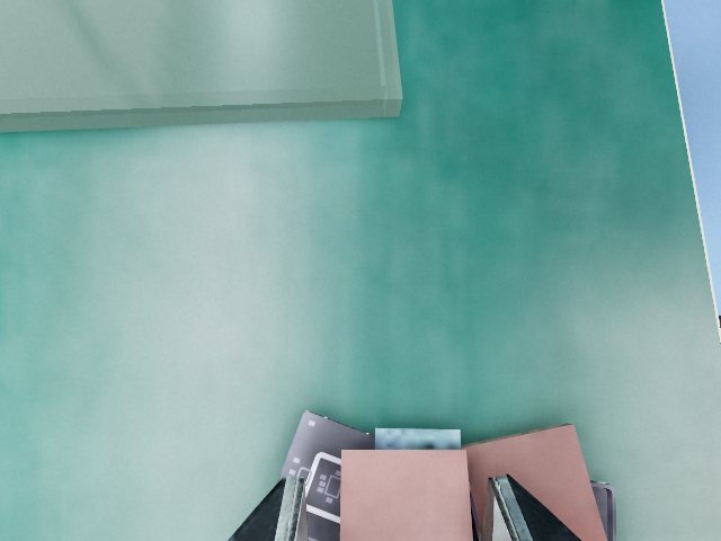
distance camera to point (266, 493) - 6.0 inches
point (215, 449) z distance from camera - 6.1 inches
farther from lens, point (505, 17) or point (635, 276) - Point (505, 17)
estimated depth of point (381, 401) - 6.4 inches
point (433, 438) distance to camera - 5.9 inches
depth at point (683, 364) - 6.7 inches
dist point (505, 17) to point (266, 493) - 8.6 inches
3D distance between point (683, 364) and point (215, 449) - 6.8 inches
